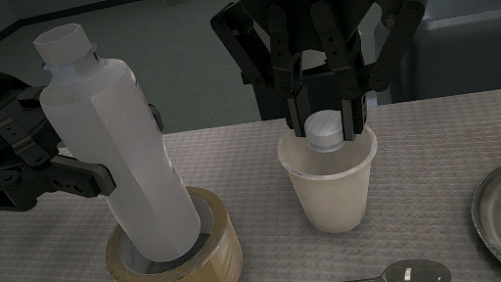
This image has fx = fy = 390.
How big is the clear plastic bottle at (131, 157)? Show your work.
Real span ~ 17.4 cm
Opposite edges: (47, 31), (191, 247)
Apparent span = sqrt((191 - 47)**2 + (247 - 31)**2) = 260 px
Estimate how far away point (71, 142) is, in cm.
22.2
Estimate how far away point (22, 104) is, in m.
0.279
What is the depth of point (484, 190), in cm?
31.7
